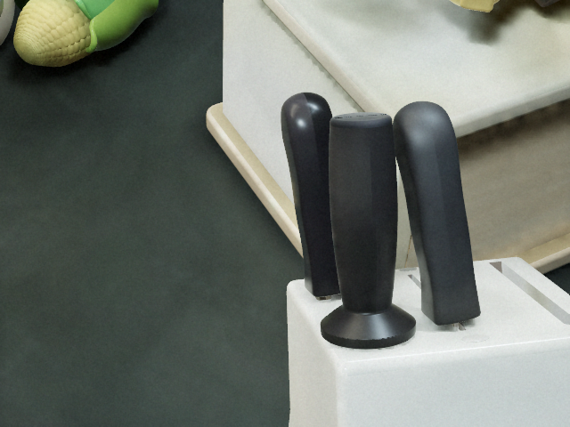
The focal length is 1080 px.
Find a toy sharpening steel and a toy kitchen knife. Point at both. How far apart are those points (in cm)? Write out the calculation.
Toy sharpening steel: at (370, 190), depth ≈ 24.7 cm
Toy kitchen knife: at (448, 288), depth ≈ 26.0 cm
Difference across the image ≈ 3.0 cm
Depth difference = 26.0 − 24.7 = 1.3 cm
Straight-line distance = √(difference across the image² + depth difference²) = √(3.0² + 1.3²) = 3.3 cm
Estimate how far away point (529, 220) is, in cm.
43.3
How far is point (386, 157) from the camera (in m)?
0.248
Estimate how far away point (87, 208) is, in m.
0.470
